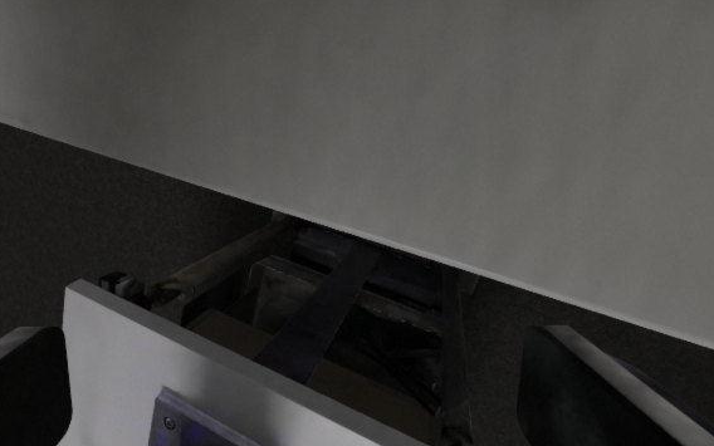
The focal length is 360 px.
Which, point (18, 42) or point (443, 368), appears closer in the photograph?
point (18, 42)

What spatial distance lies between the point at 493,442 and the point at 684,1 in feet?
4.361

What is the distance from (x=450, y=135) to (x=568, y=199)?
0.052 meters

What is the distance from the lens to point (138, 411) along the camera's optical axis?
46.1 cm

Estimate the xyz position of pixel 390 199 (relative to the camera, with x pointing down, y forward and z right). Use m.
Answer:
(-0.012, 0.170, 0.014)

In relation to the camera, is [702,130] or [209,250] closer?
[702,130]

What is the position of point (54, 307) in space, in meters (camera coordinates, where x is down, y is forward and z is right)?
(0.375, 1.501, -1.367)

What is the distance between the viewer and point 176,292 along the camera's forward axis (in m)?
0.564

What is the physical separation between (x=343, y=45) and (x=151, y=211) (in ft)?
4.449

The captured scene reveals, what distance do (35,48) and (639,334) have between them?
1300 millimetres

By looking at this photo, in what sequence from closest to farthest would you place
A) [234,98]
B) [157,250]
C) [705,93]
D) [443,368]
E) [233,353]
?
[705,93] → [234,98] → [233,353] → [443,368] → [157,250]

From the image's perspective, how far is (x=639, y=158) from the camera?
148 mm

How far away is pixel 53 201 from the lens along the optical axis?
1.362 meters

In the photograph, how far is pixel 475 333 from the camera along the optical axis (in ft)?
3.724

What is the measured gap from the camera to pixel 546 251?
163 millimetres

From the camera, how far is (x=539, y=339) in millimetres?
69

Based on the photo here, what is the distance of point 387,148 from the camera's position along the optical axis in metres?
0.165

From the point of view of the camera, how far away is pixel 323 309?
64.7 cm

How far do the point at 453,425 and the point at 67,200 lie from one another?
1606mm

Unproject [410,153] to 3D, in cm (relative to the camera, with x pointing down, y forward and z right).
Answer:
(-3.2, 16.3, 2.2)

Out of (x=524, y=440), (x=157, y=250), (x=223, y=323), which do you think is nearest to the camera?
(x=223, y=323)

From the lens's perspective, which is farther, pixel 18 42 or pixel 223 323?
pixel 223 323

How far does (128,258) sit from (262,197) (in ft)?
4.773
